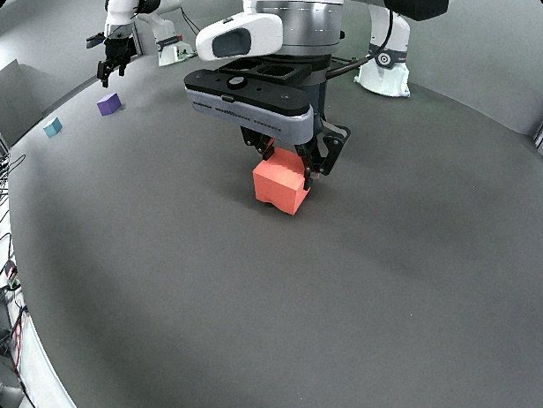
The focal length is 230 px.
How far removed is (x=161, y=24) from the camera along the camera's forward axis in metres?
0.803

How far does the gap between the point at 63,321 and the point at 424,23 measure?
3.967 feet

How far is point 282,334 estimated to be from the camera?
0.230 metres

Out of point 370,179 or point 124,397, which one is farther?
point 370,179

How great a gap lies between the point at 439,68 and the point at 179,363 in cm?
106.2

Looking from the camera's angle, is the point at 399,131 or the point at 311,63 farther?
the point at 399,131

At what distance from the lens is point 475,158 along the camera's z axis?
403 mm

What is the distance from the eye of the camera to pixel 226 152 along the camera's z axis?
0.437m

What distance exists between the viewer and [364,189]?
1.171 ft

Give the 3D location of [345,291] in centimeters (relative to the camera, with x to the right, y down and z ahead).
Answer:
(8.8, 10.5, 25.6)

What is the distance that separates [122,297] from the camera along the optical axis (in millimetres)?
260

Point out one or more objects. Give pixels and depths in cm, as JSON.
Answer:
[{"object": "purple block", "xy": [104, 107], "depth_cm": 63.3}, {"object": "coral block", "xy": [271, 175], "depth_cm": 29.9}]

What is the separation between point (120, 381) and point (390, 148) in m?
0.595

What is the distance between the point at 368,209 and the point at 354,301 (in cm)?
14.4

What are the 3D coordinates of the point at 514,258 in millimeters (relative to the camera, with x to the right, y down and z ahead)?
(428, 94, 240)

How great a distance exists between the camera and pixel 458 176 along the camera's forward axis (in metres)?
0.368

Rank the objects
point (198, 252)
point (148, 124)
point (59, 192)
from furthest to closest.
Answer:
1. point (148, 124)
2. point (59, 192)
3. point (198, 252)

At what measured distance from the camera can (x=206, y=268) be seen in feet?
0.940
